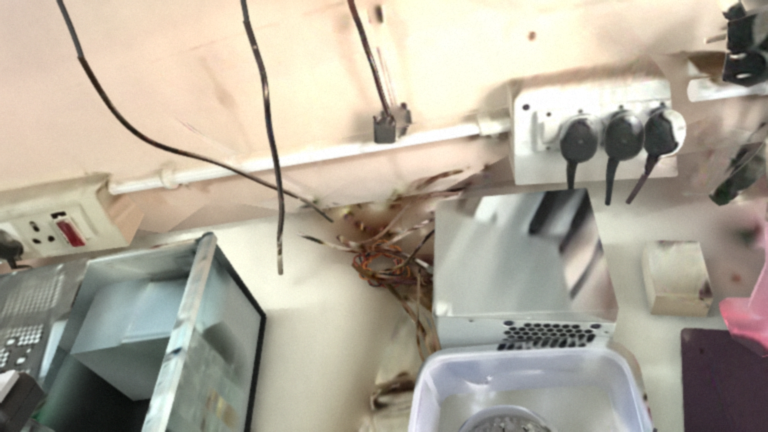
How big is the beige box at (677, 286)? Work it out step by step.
True span: about 7.7 cm
Opposite edges: (677, 240), (677, 315)
Apparent span = 315 - 240 = 75 px
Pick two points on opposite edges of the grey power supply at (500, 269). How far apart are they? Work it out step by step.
True span: about 15.1 cm
Opposite edges: (433, 273), (606, 263)
Apparent span = sqrt((606 - 433)^2 + (273 - 263)^2) = 173 px
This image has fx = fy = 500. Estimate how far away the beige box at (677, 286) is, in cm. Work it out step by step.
Depth = focal length * true span / apparent span = 500 * 7.7 / 75 = 51.3 cm
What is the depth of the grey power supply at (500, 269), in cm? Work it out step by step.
Depth = focal length * true span / apparent span = 500 * 15.1 / 173 = 43.6 cm
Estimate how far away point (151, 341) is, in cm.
48.2
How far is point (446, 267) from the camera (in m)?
0.47
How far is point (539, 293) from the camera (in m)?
0.43
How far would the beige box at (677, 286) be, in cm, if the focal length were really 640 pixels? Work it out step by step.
Depth = focal length * true span / apparent span = 640 * 7.7 / 75 = 65.7 cm
